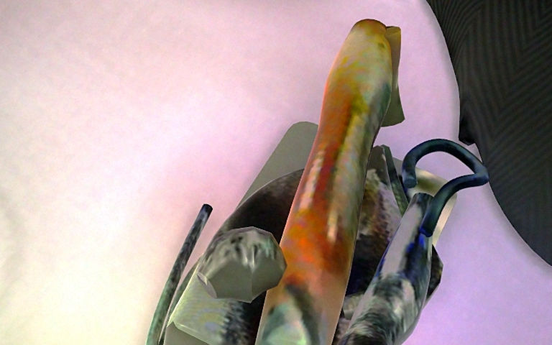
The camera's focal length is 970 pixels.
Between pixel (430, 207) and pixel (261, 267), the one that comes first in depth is pixel (261, 267).
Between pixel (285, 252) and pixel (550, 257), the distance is 21 centimetres.
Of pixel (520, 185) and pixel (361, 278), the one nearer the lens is pixel (361, 278).
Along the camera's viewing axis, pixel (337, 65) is 50 centimetres out.
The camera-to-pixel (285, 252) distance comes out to 42 centimetres.
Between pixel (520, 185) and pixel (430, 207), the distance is 12 centimetres.
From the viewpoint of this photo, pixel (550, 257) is 56 centimetres away.
